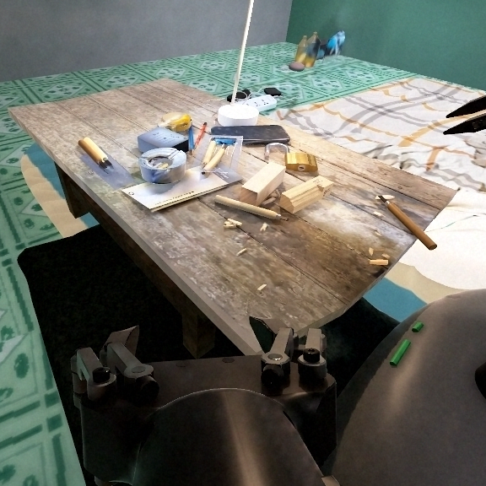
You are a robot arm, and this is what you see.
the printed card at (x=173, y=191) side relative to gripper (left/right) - Left
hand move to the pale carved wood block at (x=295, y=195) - Right 18 centimetres, up 12 centimetres, forward 28 centimetres
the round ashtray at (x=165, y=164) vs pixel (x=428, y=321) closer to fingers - Pixel (x=428, y=321)
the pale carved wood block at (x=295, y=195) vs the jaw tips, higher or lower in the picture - Higher
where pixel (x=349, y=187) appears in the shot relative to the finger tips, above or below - Above
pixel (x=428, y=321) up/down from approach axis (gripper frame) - Down 5 centimetres
